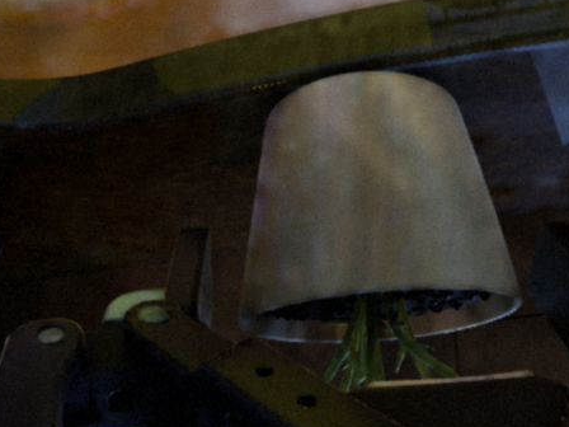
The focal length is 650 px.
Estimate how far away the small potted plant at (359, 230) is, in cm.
16.9
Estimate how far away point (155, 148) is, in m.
0.21
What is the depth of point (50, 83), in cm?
20.0
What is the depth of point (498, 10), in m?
0.16
